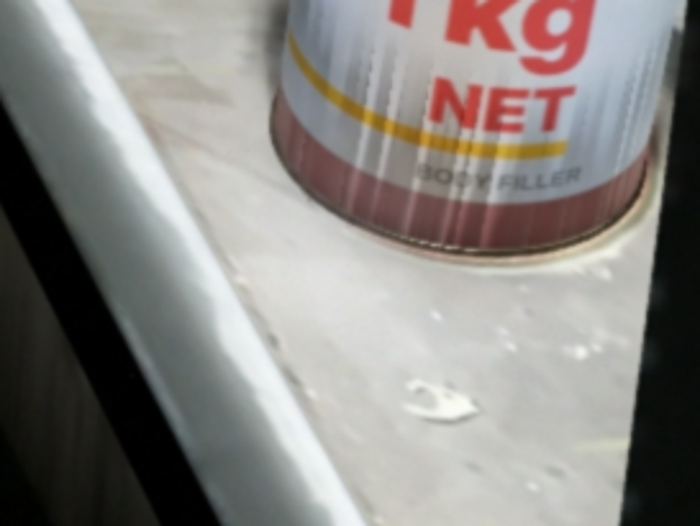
Range to the point at [180, 224]? (Unit: millimeters) Answer: 717 mm
Camera-to-point at [16, 263] range? (Unit: millimeters) Answer: 945 mm
Guess how far the point at [450, 47] is from the lens. (Unit: millimeters) Answer: 906 mm
How far does the point at [573, 283] lie from the point of view of this shot? (Unit: millimeters) Answer: 942 mm
What depth does the camera see the point at [308, 391] at? (Unit: millimeters) Answer: 892 mm
